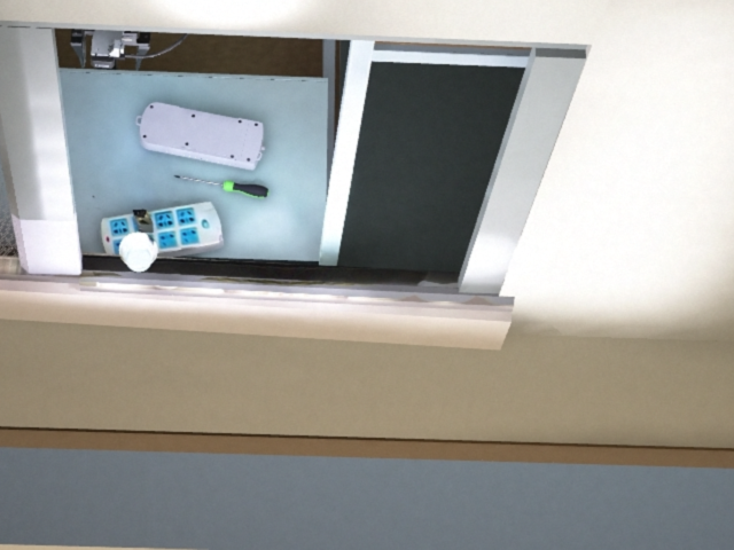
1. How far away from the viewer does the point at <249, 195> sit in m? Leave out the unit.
4.39
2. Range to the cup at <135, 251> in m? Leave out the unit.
4.20
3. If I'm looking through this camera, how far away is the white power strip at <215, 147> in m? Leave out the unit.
4.40
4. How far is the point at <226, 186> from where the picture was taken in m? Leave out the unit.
4.39
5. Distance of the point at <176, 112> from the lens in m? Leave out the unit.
4.42
